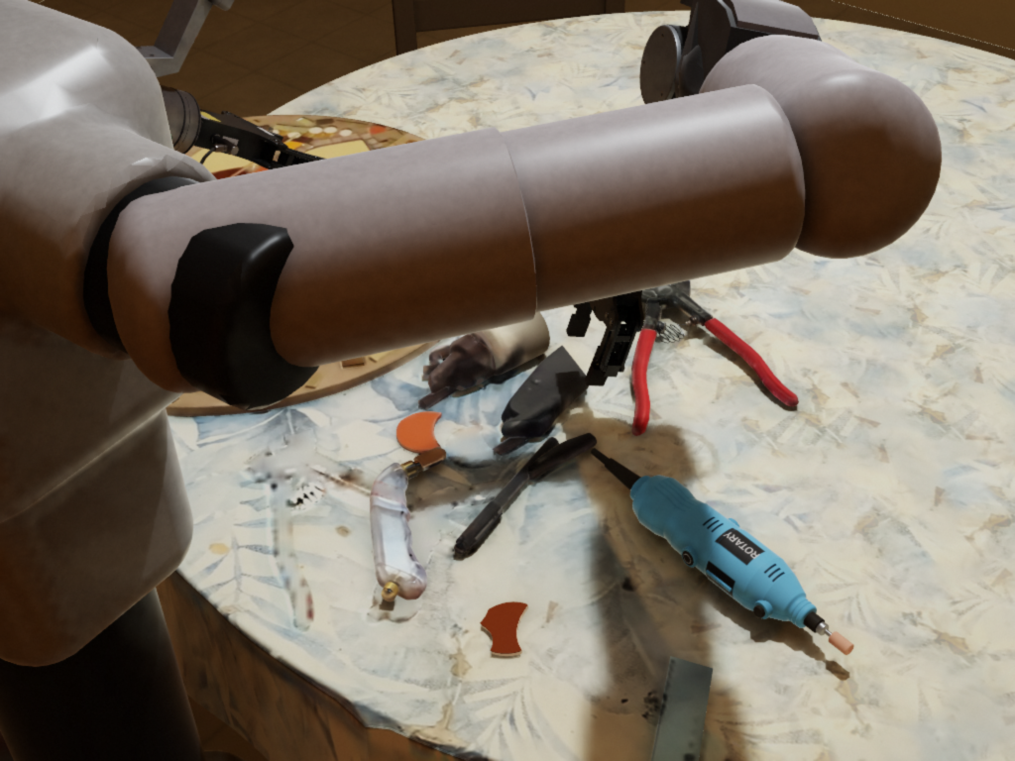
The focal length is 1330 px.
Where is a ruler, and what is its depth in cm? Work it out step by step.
Pixel: (687, 693)
Edge pixels: (661, 708), (705, 716)
Size in pixels = sqrt((705 - 661)^2 + (716 - 708)^2) = 45 px
Real size ≈ 3.0 cm
Distance from the camera = focal length * real size / size in pixels = 1330 * 3.0 / 45 = 88.7 cm
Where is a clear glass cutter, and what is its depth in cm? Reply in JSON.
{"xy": [412, 578], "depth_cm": 99.1}
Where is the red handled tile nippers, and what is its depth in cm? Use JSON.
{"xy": [685, 302], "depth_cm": 123.3}
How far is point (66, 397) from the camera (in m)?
0.671
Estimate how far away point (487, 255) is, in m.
0.566
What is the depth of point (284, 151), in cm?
119.9
